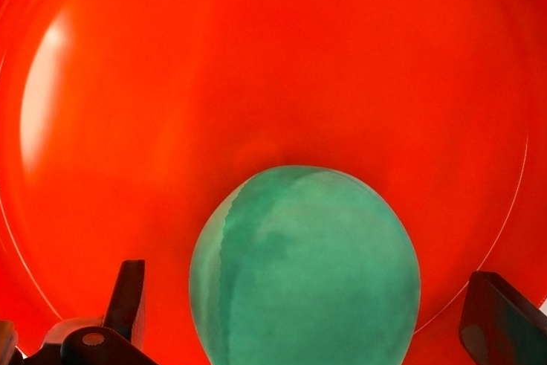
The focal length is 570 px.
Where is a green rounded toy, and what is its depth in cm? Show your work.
Pixel: (266, 296)
Edges: (189, 292), (420, 292)
Apparent size = 420 - 189 = 231 px
True size ≈ 5.7 cm
Distance from the camera = focal length × true size / apparent size = 570 × 5.7 / 231 = 14.1 cm
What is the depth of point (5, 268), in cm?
18.1
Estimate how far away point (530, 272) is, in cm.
17.2
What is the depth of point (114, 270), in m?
0.188
